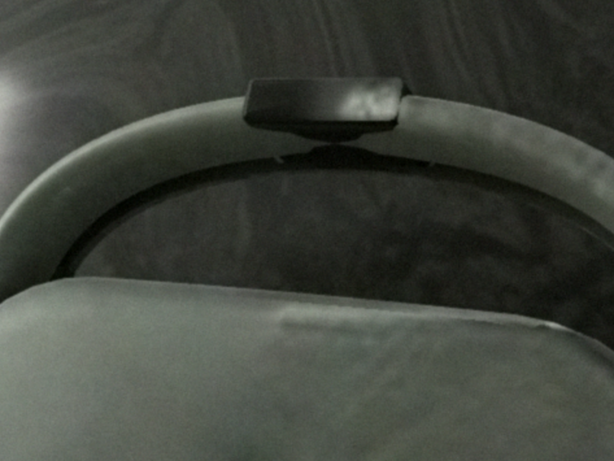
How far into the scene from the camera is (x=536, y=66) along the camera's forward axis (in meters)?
0.333

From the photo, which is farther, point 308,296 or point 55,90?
point 55,90

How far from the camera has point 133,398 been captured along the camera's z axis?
235mm

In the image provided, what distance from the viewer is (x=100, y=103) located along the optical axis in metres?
0.407

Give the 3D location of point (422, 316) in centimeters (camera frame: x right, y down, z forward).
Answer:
(2.8, 2.1, 22.1)

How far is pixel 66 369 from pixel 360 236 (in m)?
0.128

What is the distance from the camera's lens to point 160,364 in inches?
9.32

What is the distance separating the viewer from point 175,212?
37.2 centimetres

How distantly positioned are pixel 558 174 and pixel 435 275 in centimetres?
9.5

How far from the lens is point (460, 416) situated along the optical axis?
203 mm

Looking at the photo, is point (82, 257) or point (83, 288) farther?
point (82, 257)

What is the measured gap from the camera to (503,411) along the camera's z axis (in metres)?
0.201

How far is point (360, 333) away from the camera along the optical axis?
222mm

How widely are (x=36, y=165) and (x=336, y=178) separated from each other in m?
0.144

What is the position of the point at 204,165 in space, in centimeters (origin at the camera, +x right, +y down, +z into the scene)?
(-3.3, -2.1, 29.9)

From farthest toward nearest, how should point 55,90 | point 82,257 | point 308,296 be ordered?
point 55,90 → point 82,257 → point 308,296

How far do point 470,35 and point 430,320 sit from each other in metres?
0.164
